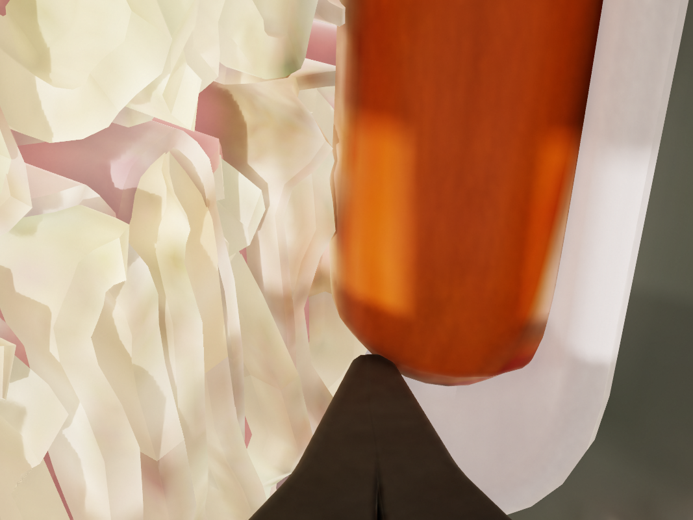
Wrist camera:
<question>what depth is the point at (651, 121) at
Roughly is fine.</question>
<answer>7 centimetres.</answer>
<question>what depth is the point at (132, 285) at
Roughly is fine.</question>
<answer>8 centimetres.</answer>
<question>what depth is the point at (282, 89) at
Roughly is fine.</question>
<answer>10 centimetres.</answer>
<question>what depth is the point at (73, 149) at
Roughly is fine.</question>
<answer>8 centimetres.</answer>
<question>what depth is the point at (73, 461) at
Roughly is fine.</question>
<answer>8 centimetres.</answer>
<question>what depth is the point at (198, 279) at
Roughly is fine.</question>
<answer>9 centimetres.</answer>
